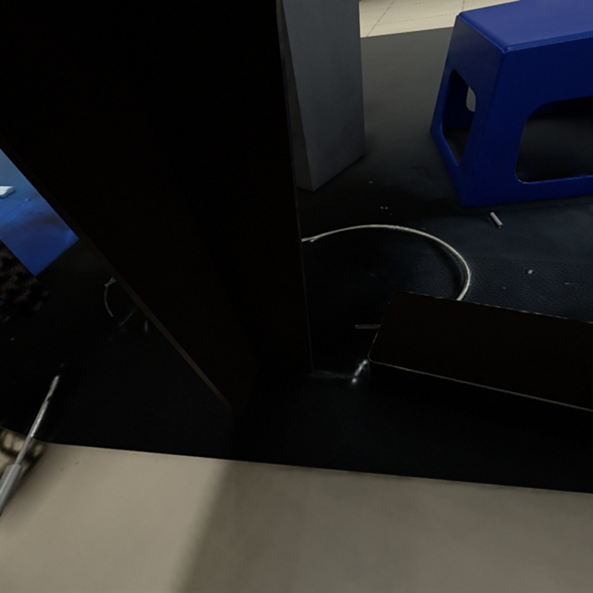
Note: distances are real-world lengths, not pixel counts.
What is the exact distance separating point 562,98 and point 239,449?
1.582ft

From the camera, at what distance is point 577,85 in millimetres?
378

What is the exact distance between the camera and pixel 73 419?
0.351 meters

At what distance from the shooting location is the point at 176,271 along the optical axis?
0.220m

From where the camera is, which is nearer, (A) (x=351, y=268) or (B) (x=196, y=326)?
(B) (x=196, y=326)

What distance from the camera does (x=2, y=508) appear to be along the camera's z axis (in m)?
0.302

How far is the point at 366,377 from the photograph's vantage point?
0.327m

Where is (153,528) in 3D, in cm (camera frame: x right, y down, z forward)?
(-10.8, 17.5, 27.3)

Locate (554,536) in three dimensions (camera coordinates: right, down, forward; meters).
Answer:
(0.163, 0.152, 0.228)

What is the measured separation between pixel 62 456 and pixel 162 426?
0.095 m

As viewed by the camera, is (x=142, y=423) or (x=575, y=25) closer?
(x=142, y=423)

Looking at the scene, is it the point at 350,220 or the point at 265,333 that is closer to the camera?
the point at 265,333

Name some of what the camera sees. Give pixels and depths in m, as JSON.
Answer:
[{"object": "black rectangular slab", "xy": [537, 355], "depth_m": 0.273}, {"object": "light grey rod", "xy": [9, 473], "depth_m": 0.318}, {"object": "blue stool", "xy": [519, 51], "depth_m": 0.365}]

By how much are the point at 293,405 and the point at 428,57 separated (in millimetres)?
1035

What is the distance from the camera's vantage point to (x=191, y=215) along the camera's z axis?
231mm

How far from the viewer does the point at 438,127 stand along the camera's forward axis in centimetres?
59.5

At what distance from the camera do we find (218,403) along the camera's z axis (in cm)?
33.5

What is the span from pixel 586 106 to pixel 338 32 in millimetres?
443
